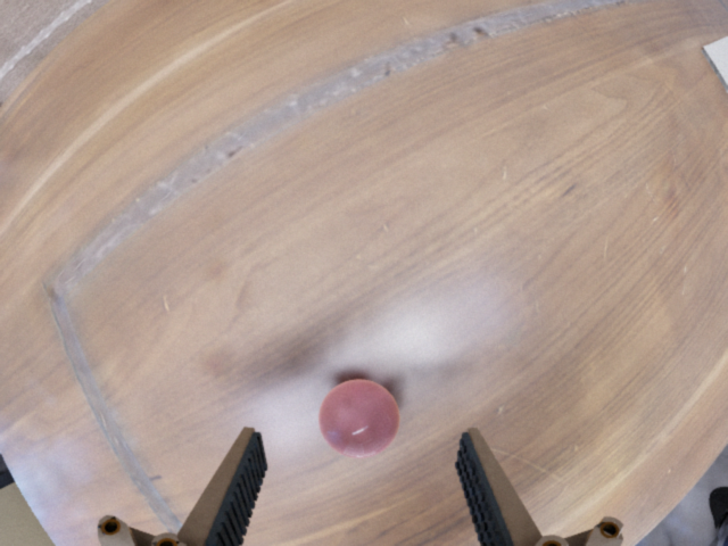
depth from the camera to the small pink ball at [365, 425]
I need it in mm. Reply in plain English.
Relative to the camera, the small pink ball at [365, 425] sits at a depth of 145 millimeters.
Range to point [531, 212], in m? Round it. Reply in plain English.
In camera coordinates, point [531, 212] has a depth of 0.19 meters.
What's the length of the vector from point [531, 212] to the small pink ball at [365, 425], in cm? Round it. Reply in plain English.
The 3D distance between point [531, 212] and the small pink ball at [365, 425] comes to 16 centimeters.
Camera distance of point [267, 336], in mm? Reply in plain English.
From where the picture was taken, point [267, 336] is about 188 millimeters away.
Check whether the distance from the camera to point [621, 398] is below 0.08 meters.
nope
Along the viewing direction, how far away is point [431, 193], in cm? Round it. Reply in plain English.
Looking through the camera, point [431, 193] is about 19 centimeters away.
